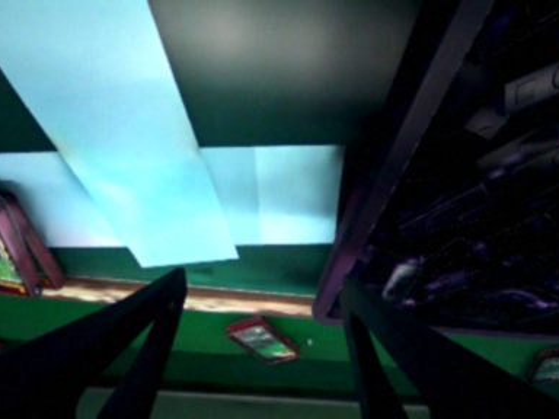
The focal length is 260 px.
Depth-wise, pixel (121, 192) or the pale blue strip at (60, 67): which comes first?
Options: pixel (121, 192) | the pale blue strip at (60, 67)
the pale blue strip at (60, 67)
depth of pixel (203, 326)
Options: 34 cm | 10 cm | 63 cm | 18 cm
34 cm
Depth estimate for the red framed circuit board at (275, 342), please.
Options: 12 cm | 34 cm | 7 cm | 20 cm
34 cm
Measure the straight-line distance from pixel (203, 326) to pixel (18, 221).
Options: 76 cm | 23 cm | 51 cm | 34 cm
23 cm
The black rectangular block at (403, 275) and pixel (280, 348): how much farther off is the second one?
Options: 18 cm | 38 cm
18 cm
